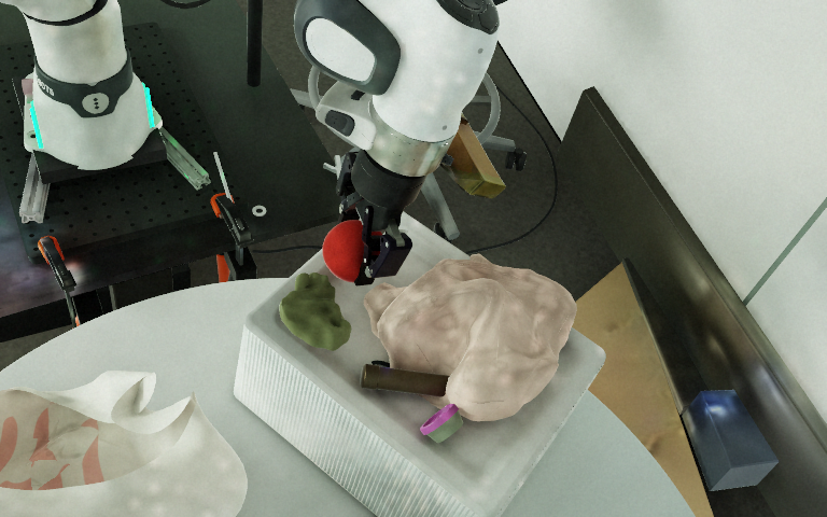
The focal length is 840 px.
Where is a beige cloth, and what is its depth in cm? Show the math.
Location: (486, 344)
Endpoints: (364, 297), (558, 365)
Size in the image = sqrt((558 - 364)^2 + (365 - 297)^2) = 206 px
Physical size: about 22.6 cm
Depth = focal length * physical size / size in the image = 840 * 22.6 / 206 = 92.2 cm
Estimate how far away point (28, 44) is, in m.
1.370
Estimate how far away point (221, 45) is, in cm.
146.7
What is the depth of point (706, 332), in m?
2.006
